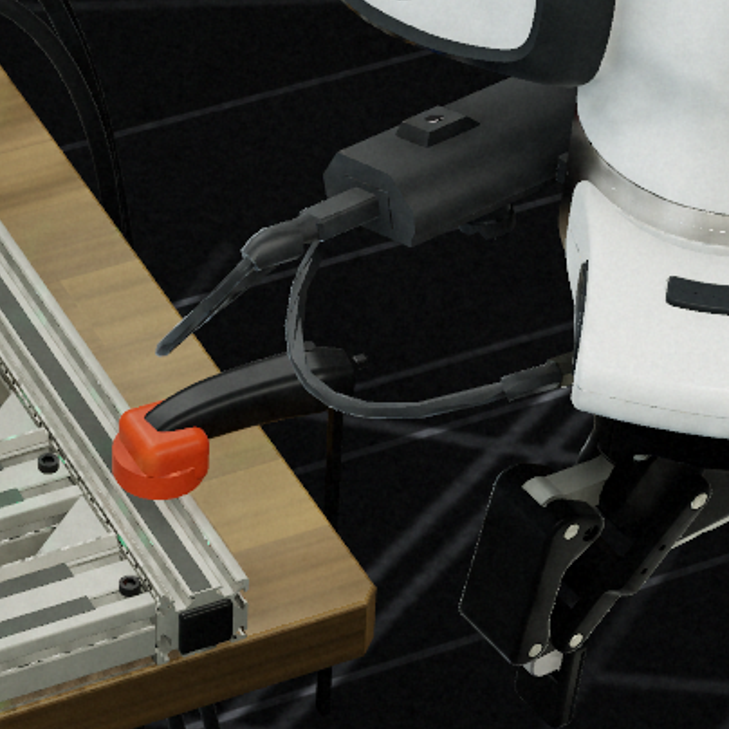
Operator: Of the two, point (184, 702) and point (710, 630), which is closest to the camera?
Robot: point (184, 702)
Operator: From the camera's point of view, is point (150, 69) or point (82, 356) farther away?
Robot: point (150, 69)
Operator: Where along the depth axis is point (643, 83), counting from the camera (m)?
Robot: about 1.29 metres
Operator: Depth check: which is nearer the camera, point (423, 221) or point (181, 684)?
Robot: point (423, 221)
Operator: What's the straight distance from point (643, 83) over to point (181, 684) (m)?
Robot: about 0.56 metres
